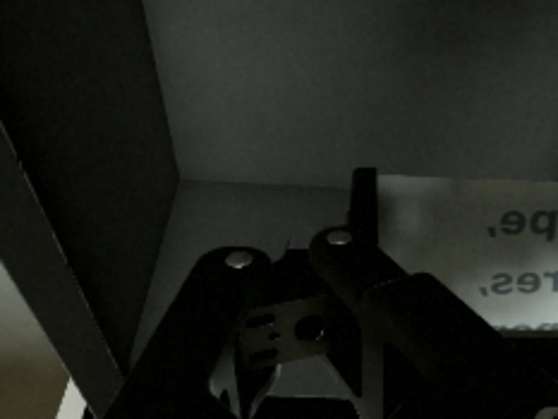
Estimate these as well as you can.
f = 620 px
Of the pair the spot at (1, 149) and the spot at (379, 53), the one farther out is the spot at (379, 53).
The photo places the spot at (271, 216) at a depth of 51.6 cm.
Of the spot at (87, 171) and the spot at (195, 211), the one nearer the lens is the spot at (87, 171).
